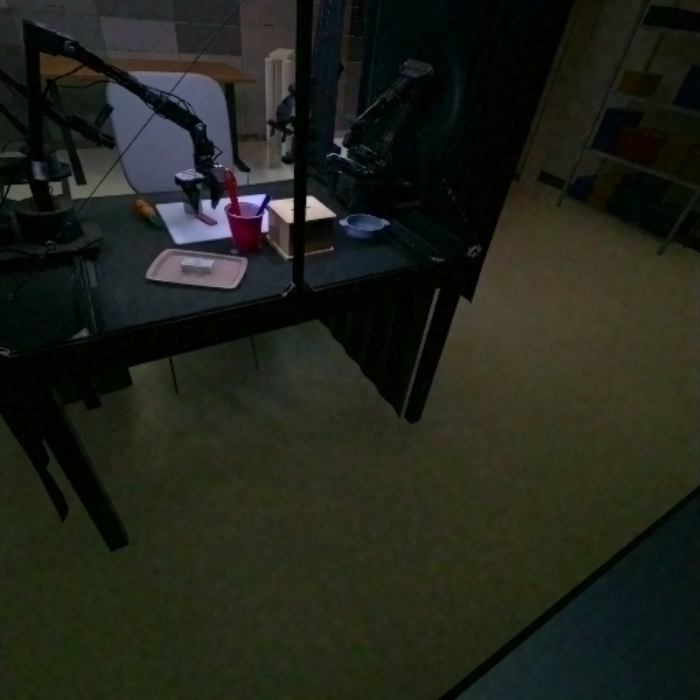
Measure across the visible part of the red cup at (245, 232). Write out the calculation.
Actual size ≈ 13.6 cm
Edge pixels: (244, 202), (247, 252)
Apparent size = √((247 − 244)² + (252 − 202)²) = 50 px
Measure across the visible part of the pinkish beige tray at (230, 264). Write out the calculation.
Actual size ≈ 22.5 cm
Edge pixels: (151, 263), (243, 273)
Apparent size = √((243 − 151)² + (273 − 263)²) = 93 px
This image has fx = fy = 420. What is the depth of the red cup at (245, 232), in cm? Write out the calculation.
Distance from the camera = focal length × actual size / apparent size = 420 × 13.6 / 50 = 114.2 cm
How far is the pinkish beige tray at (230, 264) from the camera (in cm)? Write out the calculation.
Distance from the camera = focal length × actual size / apparent size = 420 × 22.5 / 93 = 101.6 cm
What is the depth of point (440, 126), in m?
1.386
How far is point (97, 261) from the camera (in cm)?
105.2
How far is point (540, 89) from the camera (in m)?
0.992
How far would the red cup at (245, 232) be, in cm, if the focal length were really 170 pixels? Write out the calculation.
Distance from the camera = focal length × actual size / apparent size = 170 × 13.6 / 50 = 46.2 cm
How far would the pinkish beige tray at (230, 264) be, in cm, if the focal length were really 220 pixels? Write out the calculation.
Distance from the camera = focal length × actual size / apparent size = 220 × 22.5 / 93 = 53.2 cm
